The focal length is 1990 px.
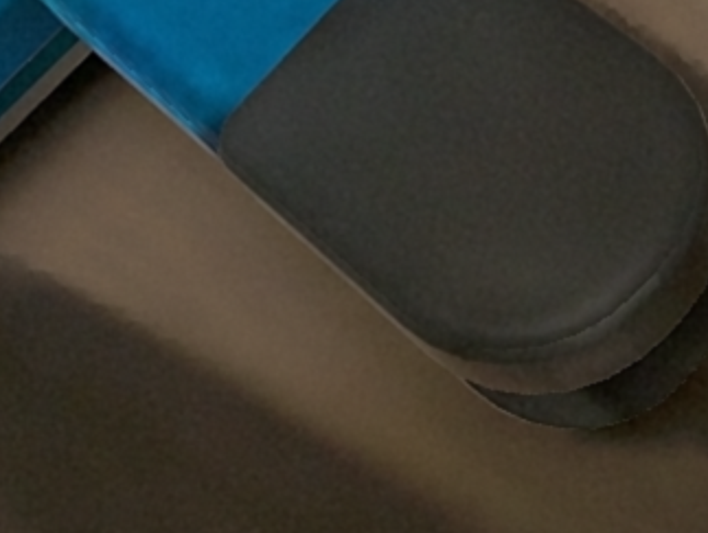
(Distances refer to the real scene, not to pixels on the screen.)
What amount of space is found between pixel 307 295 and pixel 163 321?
1.0 cm

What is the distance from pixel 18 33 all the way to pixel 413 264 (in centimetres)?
3.5

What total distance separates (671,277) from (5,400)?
0.055 metres

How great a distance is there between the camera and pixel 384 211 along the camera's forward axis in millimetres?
111

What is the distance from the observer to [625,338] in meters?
0.107

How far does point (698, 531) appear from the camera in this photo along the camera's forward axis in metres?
0.140

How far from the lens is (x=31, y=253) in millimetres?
141

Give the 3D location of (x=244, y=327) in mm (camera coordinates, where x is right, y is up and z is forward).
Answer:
(-8, -4, 141)

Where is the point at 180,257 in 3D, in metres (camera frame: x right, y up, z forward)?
(-0.012, 0.001, 0.141)

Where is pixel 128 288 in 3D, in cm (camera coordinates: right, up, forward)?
(-1.6, -0.2, 14.1)

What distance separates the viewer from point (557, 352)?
106mm

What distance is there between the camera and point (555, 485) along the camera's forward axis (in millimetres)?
140

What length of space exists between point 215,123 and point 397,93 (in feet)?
0.037

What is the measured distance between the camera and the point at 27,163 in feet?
0.465

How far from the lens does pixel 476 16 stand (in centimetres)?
11.4

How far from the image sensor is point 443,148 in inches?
4.39

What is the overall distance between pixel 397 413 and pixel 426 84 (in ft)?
0.112
